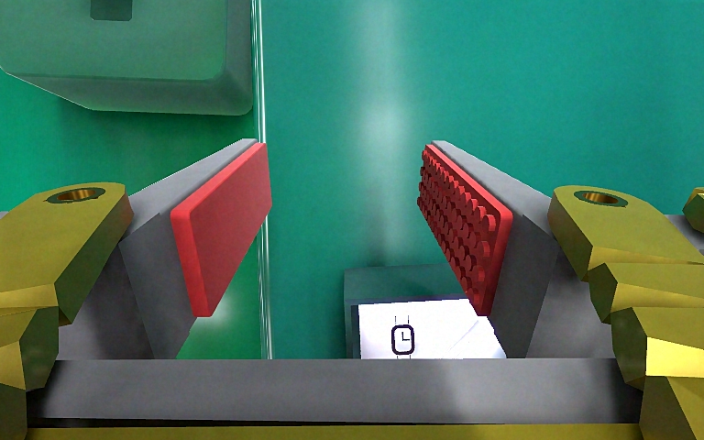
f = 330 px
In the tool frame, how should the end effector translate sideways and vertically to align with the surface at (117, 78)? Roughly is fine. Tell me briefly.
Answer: Move 10 cm left and 3 cm up.
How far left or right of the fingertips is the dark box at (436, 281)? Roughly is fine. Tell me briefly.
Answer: It comes to 4 cm right.
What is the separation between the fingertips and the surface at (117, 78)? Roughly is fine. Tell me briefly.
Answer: The fingertips are 12 cm from the surface at (117, 78).
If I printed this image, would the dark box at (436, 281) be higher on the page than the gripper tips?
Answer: No.
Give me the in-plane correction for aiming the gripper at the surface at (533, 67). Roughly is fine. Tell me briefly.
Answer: About 11 cm right and 3 cm up.
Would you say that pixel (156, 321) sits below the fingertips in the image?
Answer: Yes.
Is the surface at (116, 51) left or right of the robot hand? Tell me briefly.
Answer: My answer: left.
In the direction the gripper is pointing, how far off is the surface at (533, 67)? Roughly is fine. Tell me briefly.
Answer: 10 cm or so.
